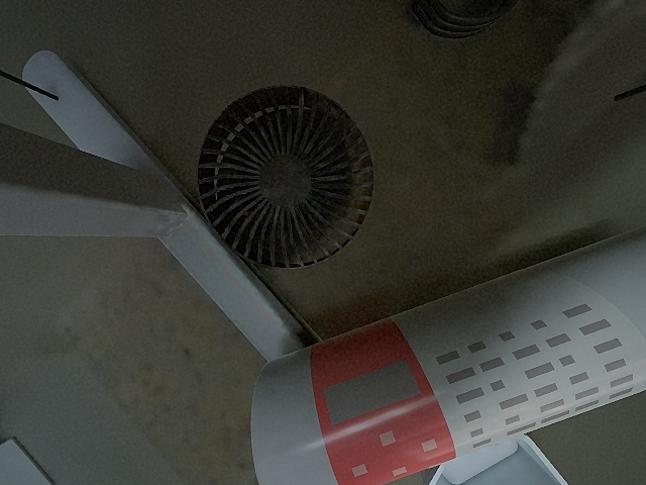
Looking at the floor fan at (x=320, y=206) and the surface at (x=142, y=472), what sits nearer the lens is the floor fan at (x=320, y=206).
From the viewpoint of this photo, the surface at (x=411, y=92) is 295 mm away.
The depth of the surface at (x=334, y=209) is 252 mm.
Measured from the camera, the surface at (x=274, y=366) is 216 mm away.
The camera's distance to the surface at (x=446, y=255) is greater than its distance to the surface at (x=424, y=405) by 136 mm.
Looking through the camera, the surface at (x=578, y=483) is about 286 mm away.
